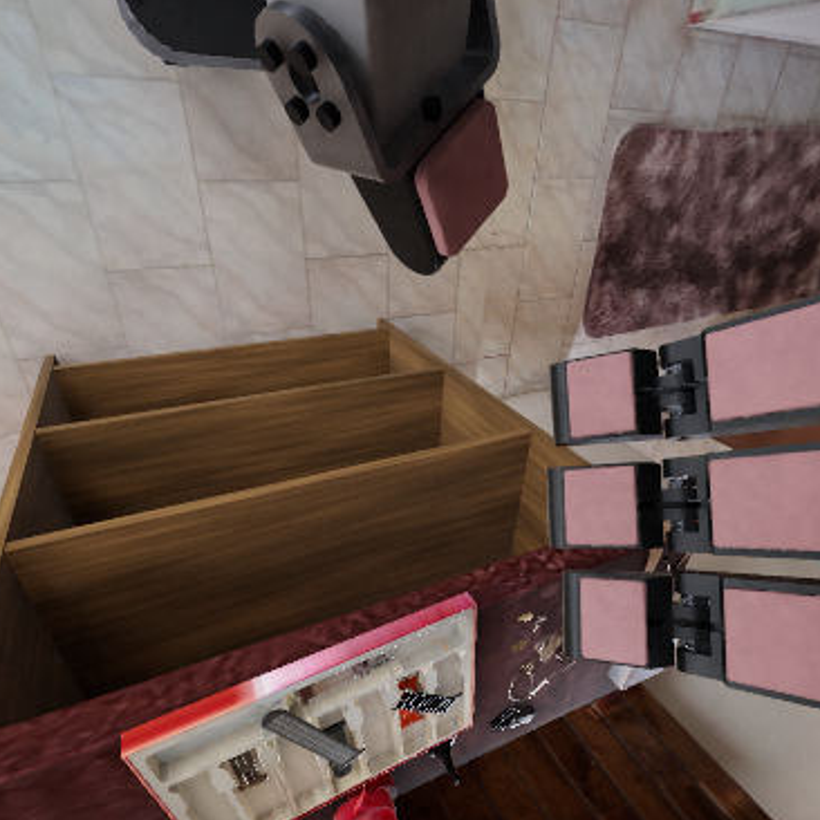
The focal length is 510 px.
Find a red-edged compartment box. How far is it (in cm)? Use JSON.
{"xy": [171, 749], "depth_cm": 44.8}
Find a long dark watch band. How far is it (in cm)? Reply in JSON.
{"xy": [314, 740], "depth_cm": 50.1}
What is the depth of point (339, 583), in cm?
90.5
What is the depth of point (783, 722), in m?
0.830
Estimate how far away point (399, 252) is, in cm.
11.6
